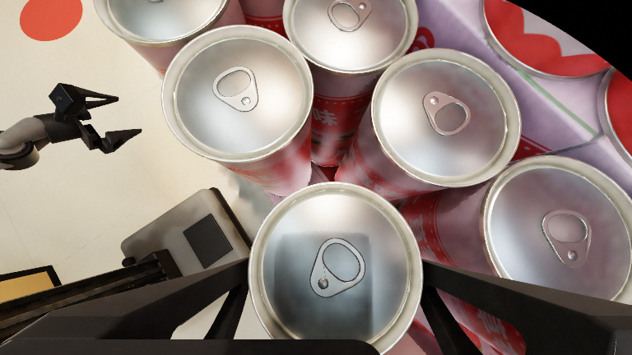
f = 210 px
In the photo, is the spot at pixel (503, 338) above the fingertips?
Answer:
No
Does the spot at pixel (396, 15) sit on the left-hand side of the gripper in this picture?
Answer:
No
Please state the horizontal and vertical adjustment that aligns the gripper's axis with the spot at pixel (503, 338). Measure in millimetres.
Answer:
Right: 123 millimetres, down: 67 millimetres
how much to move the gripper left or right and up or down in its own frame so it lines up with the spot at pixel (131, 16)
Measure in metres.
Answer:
Left: 0.115 metres, up: 0.142 metres
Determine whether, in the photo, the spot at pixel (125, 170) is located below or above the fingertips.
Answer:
Above
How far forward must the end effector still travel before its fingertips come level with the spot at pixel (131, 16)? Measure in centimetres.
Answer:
2.8 centimetres
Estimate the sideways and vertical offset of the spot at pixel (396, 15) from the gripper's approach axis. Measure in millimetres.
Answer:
Right: 40 millimetres, up: 145 millimetres
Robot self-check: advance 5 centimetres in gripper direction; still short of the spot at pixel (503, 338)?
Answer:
No
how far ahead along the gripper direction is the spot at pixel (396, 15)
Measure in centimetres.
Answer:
3.3 centimetres
